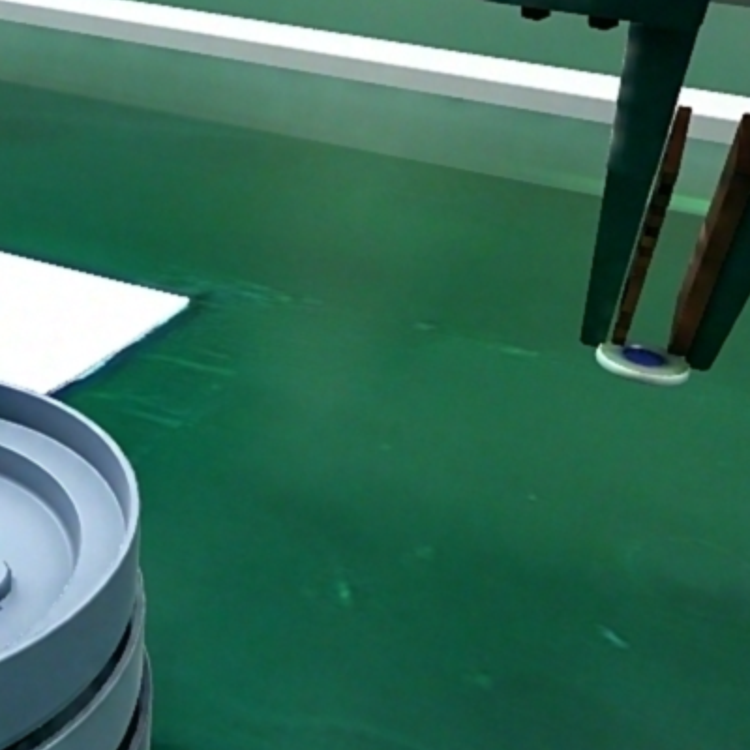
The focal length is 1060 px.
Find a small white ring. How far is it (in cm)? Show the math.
Location: (659, 368)
Endpoints: (596, 351), (689, 374)
Size in pixels = sqrt((689 - 596)**2 + (374 - 351)**2) = 96 px
Real size ~ 1.5 cm
Distance = focal length * real size / size in pixels = 1060 * 1.5 / 96 = 16.6 cm
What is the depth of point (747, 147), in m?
0.15
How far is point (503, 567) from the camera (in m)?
0.20
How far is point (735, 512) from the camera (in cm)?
22.8
